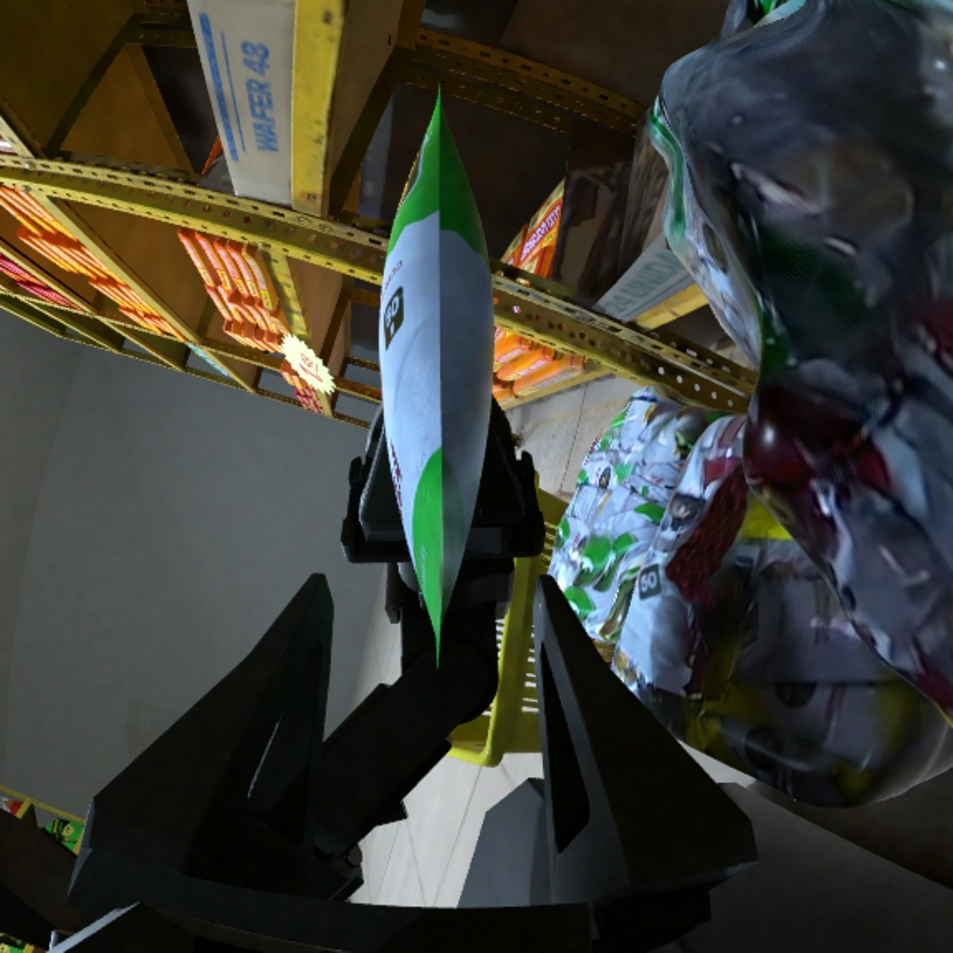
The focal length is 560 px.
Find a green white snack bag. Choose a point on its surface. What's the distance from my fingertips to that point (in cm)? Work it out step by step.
Where the fingertips would meet: pixel (431, 590), depth: about 13.1 cm
Green white snack bag: pixel (426, 467), depth: about 12.4 cm
Forward = object depth - fingertip depth = 12.4 - 13.1 = -0.7 cm
Right of the fingertips: about -0.1 cm
Down from the fingertips: about -2.9 cm
Distance = sqrt(forward^2 + right^2 + down^2) = sqrt((-0.7)^2 + (-0.1)^2 + (-2.9)^2) = 3.0 cm
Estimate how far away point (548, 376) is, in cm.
66.0
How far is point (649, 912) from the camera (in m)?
0.066
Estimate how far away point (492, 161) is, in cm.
82.5
